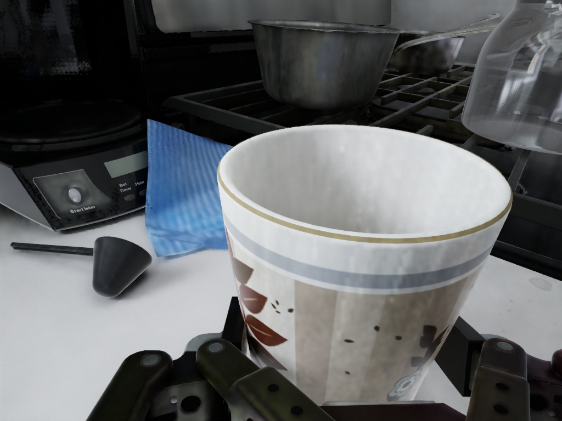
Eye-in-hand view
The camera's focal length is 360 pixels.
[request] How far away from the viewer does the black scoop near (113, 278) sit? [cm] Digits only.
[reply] 20.8
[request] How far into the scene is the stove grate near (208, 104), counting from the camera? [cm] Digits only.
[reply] 46.6
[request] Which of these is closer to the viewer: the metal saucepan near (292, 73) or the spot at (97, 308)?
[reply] spot at (97, 308)
